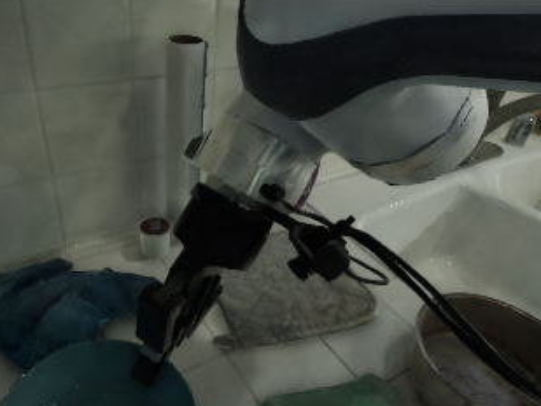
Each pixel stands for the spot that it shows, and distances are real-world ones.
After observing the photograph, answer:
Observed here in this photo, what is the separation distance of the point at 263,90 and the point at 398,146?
0.085 meters

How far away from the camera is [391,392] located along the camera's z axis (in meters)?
0.445

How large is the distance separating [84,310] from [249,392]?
0.195 m

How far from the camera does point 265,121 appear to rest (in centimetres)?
30.8

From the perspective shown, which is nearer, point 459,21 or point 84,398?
point 459,21

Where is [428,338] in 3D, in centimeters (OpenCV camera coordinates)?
(17.9, 16.1, 53.2)

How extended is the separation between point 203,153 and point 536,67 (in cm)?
22.4

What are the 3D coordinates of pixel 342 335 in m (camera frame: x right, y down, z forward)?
(0.079, 0.157, 0.519)

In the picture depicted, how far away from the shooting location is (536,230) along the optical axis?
2.810ft

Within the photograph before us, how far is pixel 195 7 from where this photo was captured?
1.668 ft

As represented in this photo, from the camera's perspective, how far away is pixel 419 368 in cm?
46.0

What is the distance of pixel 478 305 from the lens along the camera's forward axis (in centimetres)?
52.8

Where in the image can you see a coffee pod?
(151, 237)

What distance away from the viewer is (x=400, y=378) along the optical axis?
1.579 ft

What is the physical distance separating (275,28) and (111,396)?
317 mm

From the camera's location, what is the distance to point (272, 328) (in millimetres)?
502

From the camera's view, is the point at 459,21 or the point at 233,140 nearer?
the point at 459,21
